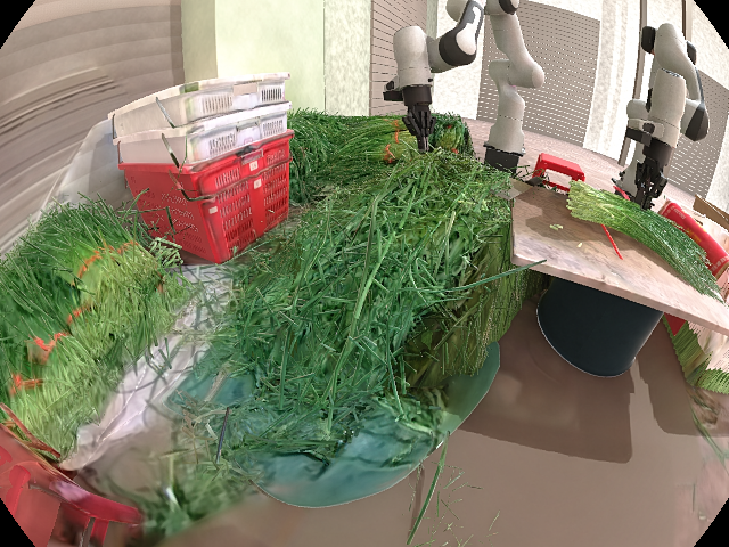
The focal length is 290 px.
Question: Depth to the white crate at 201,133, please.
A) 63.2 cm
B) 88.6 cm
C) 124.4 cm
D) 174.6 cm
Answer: A) 63.2 cm

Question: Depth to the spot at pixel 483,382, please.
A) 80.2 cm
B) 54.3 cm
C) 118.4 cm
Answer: B) 54.3 cm

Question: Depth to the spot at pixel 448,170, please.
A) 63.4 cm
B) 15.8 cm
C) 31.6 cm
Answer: A) 63.4 cm

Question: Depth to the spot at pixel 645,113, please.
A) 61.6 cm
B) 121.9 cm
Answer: A) 61.6 cm

